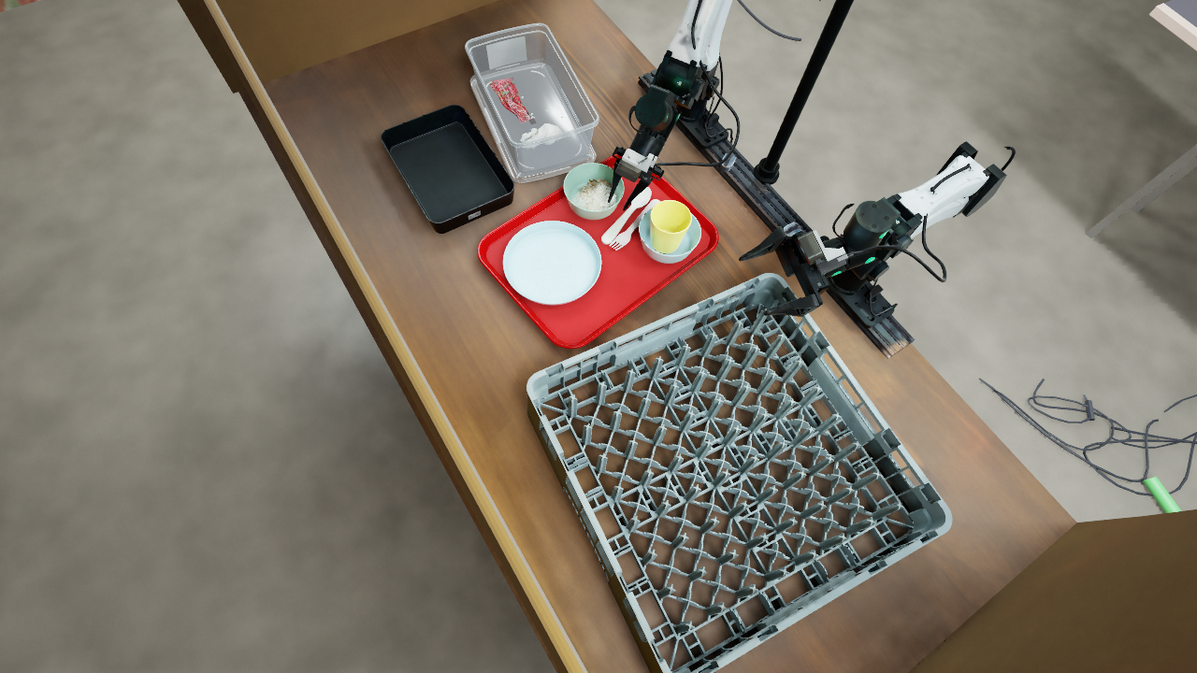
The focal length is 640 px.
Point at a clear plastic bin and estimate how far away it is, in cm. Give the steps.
Location: (550, 103)
Opposite edges: (492, 114), (575, 74)
Size in the image = sqrt((575 - 492)^2 + (114 - 74)^2) = 92 px
Actual size ≈ 19.0 cm
Depth = focal length * actual size / size in the image = 640 * 19.0 / 92 = 132.2 cm
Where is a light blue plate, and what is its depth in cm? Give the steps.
Location: (557, 272)
Opposite edges: (503, 262), (601, 262)
Size in the image = 601 - 503 = 98 px
Actual size ≈ 18.6 cm
Depth = focal length * actual size / size in the image = 640 * 18.6 / 98 = 121.5 cm
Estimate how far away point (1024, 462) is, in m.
1.908
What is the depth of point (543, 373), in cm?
102.0
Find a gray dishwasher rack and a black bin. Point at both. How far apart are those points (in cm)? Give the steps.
Gray dishwasher rack: at (930, 521), depth ≈ 98.7 cm
Black bin: at (425, 145), depth ≈ 134.3 cm
Gap in the image plane ≈ 111.3 cm
Depth gap = 134.3 - 98.7 = 35.6 cm
Straight-line distance = sqrt(gap in the image plane^2 + depth gap^2) = sqrt(111.3^2 + 35.6^2) = 116.9 cm
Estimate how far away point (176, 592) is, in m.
1.638
